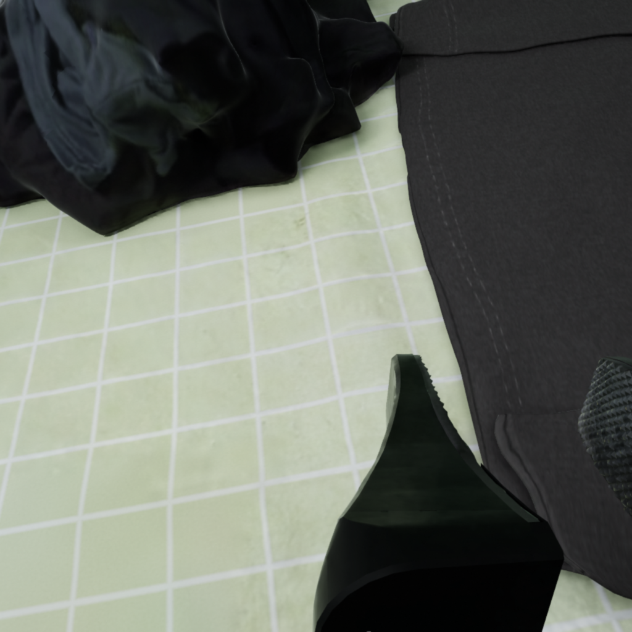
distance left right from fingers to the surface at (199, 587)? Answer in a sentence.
I need to move sideways to line up with the surface at (199, 587), and the move is 9.7 centimetres left.
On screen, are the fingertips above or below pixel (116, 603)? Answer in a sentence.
The fingertips appear above pixel (116, 603) in the 2D image.
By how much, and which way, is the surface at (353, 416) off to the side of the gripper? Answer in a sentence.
In the left-right direction, the surface at (353, 416) is displaced from the claw by 2.2 centimetres left.
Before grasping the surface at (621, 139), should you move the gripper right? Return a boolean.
True
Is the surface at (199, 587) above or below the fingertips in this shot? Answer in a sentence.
In the shot, the surface at (199, 587) is below the fingertips.
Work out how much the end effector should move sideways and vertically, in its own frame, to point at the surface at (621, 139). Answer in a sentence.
The in-plane displacement from the gripper axis to the surface at (621, 139) amounts to 17.3 centimetres right and 1.9 centimetres up.
